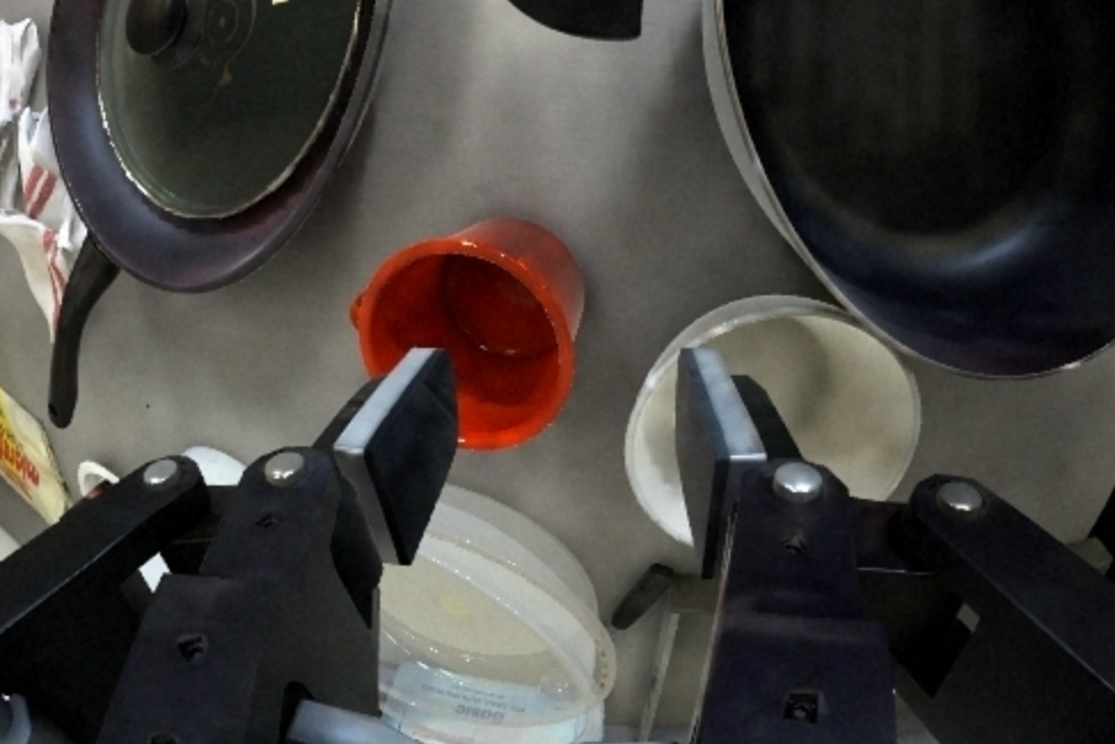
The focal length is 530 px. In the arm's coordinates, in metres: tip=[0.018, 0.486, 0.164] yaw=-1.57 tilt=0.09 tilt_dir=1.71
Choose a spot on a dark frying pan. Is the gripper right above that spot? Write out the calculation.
Dark frying pan: pixel (198, 266)
Going straight down, the gripper lands at: (622, 221)
Gap right in the image ~ -0.249 m
Gap up in the image ~ -0.013 m
Image right, in the arm's axes = (cos(yaw), sin(yaw)) = (cos(-1.57), sin(-1.57)) = (0.001, -1.000)
Image up, in the arm's axes = (-sin(yaw), cos(yaw)) = (1.000, 0.001)
Move = gap right * image right + gap up * image up = -0.249 * (0.001, -1.000) + (-0.013) * (1.000, 0.001) = (-0.013, 0.249) m
New position = tip + move = (0.018, 0.486) + (-0.013, 0.249) = (0.005, 0.735) m
Length of the move = sqrt((-0.013)**2 + 0.249**2) = 0.249 m
Lined up (within 0.02 m)? 0.249 >= 0.02, so no
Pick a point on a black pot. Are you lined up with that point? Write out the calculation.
Black pot: pixel (1013, 30)
Going straight down, the gripper lands at: (622, 221)
Gap right in the image ~ 0.210 m
Gap up in the image ~ 0.118 m
Image right, in the arm's axes = (cos(yaw), sin(yaw)) = (cos(-1.57), sin(-1.57)) = (0.001, -1.000)
Image up, in the arm's axes = (-sin(yaw), cos(yaw)) = (1.000, 0.001)
Move = gap right * image right + gap up * image up = 0.210 * (0.001, -1.000) + 0.118 * (1.000, 0.001) = (0.118, -0.210) m
New position = tip + move = (0.018, 0.486) + (0.118, -0.210) = (0.136, 0.276) m
Length of the move = sqrt(0.118**2 + (-0.210)**2) = 0.241 m
Lined up (within 0.02 m)? 0.241 >= 0.02, so no
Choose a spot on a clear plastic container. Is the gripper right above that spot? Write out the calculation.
Clear plastic container: pixel (481, 532)
Going straight down, the gripper lands at: (622, 221)
Gap right in the image ~ -0.079 m
Gap up in the image ~ -0.171 m
Image right, in the arm's axes = (cos(yaw), sin(yaw)) = (cos(-1.57), sin(-1.57)) = (0.001, -1.000)
Image up, in the arm's axes = (-sin(yaw), cos(yaw)) = (1.000, 0.001)
Move = gap right * image right + gap up * image up = -0.079 * (0.001, -1.000) + (-0.171) * (1.000, 0.001) = (-0.171, 0.079) m
New position = tip + move = (0.018, 0.486) + (-0.171, 0.079) = (-0.153, 0.565) m
Length of the move = sqrt((-0.171)**2 + 0.079**2) = 0.188 m
Lined up (within 0.02 m)? 0.188 >= 0.02, so no
